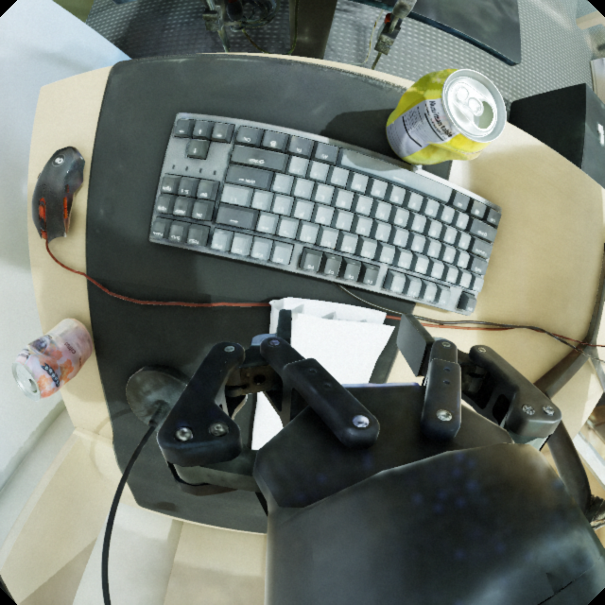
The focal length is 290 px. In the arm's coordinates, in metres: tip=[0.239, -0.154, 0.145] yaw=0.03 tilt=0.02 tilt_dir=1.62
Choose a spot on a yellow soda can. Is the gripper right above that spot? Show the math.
Yellow soda can: pixel (458, 124)
Where the gripper would land: (327, 274)
Offset right in the picture ≈ 0.070 m
Offset up in the picture ≈ 0.133 m
Picture right, in the arm's axes = (cos(yaw), sin(yaw)) = (cos(0.03), sin(0.03)) = (1.000, 0.030)
Picture up, in the arm's axes = (-sin(yaw), cos(yaw)) = (-0.030, 1.000)
Move = offset right * picture right + offset up * picture up = 0.070 * (1.000, 0.030) + 0.133 * (-0.030, 1.000) = (0.066, 0.135) m
New position = tip + move = (0.239, -0.154) + (0.066, 0.135) = (0.305, -0.019) m
Distance to move = sqrt(0.066^2 + 0.135^2) = 0.150 m
Lined up (within 0.02 m)? 0.150 >= 0.02, so no
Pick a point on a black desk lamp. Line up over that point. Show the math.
Black desk lamp: pixel (152, 403)
Where the gripper would land: (327, 274)
Offset right in the picture ≈ -0.218 m
Offset up in the picture ≈ -0.185 m
Picture right, in the arm's axes = (cos(yaw), sin(yaw)) = (cos(0.03), sin(0.03)) = (1.000, 0.030)
Picture up, in the arm's axes = (-sin(yaw), cos(yaw)) = (-0.030, 1.000)
Move = offset right * picture right + offset up * picture up = -0.218 * (1.000, 0.030) + (-0.185) * (-0.030, 1.000) = (-0.212, -0.192) m
New position = tip + move = (0.239, -0.154) + (-0.212, -0.192) = (0.027, -0.346) m
Distance to move = sqrt((-0.212)^2 + (-0.192)^2) = 0.286 m
Lined up before the move (within 0.02 m)? 0.286 >= 0.02, so no
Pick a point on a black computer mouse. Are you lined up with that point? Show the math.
Black computer mouse: pixel (58, 189)
Where the gripper would land: (327, 274)
Offset right in the picture ≈ -0.304 m
Offset up in the picture ≈ 0.097 m
Picture right, in the arm's axes = (cos(yaw), sin(yaw)) = (cos(0.03), sin(0.03)) = (1.000, 0.030)
Picture up, in the arm's axes = (-sin(yaw), cos(yaw)) = (-0.030, 1.000)
Move = offset right * picture right + offset up * picture up = -0.304 * (1.000, 0.030) + 0.097 * (-0.030, 1.000) = (-0.307, 0.088) m
New position = tip + move = (0.239, -0.154) + (-0.307, 0.088) = (-0.068, -0.066) m
Distance to move = sqrt((-0.307)^2 + 0.088^2) = 0.319 m
Lined up (within 0.02 m)? 0.319 >= 0.02, so no
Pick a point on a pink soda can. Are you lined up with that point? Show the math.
Pink soda can: pixel (60, 350)
Where the gripper would land: (327, 274)
Offset right in the picture ≈ -0.317 m
Offset up in the picture ≈ -0.091 m
Picture right, in the arm's axes = (cos(yaw), sin(yaw)) = (cos(0.03), sin(0.03)) = (1.000, 0.030)
Picture up, in the arm's axes = (-sin(yaw), cos(yaw)) = (-0.030, 1.000)
Move = offset right * picture right + offset up * picture up = -0.317 * (1.000, 0.030) + (-0.091) * (-0.030, 1.000) = (-0.314, -0.101) m
New position = tip + move = (0.239, -0.154) + (-0.314, -0.101) = (-0.075, -0.255) m
Distance to move = sqrt((-0.314)^2 + (-0.101)^2) = 0.330 m
Lined up (within 0.02 m)? 0.330 >= 0.02, so no
